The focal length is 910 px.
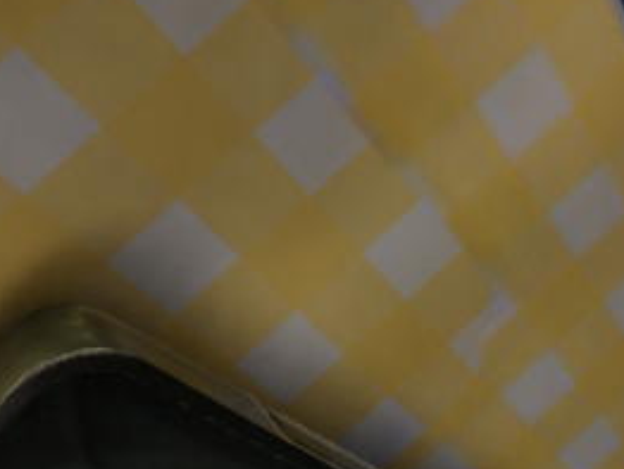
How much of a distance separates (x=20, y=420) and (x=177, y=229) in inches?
2.78

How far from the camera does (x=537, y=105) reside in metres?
0.292

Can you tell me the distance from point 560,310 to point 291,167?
0.126m

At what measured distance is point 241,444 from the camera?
11.98 inches

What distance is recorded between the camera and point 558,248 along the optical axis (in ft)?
1.055

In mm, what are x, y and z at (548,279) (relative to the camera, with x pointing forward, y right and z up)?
(327, 87, -16)

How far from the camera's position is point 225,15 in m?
0.248

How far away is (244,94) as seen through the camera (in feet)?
0.849

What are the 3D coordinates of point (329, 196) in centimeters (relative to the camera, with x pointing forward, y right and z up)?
(28.1, 0.6, 1.1)

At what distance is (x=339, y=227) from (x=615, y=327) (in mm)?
135

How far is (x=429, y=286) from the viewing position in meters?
0.309

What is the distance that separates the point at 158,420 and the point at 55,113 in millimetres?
98

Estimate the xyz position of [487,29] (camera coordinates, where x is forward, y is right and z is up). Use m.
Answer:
(0.275, 0.052, 0.060)

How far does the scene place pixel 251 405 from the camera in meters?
0.287

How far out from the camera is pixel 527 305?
329 mm

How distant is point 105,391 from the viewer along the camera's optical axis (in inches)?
10.96
